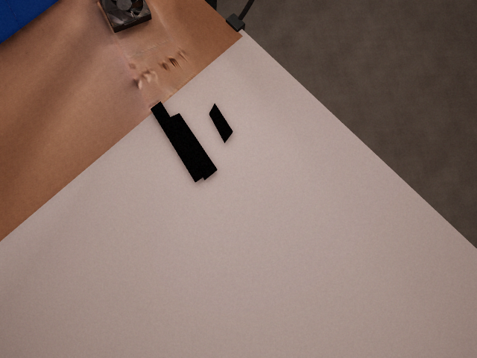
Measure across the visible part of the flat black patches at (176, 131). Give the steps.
Real size ~ 19.9 cm
Edge pixels: (158, 103), (207, 178)
Size in pixels = sqrt((207 - 158)**2 + (178 - 103)**2) = 90 px
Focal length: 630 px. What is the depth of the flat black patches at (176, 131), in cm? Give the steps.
Depth = focal length * real size / size in pixels = 630 * 19.9 / 90 = 139.3 cm
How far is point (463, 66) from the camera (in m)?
2.271
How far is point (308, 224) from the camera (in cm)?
130.4
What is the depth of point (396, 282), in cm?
127.8
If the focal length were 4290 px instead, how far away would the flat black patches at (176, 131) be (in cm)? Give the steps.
Depth = focal length * real size / size in pixels = 4290 * 19.9 / 90 = 948.6 cm
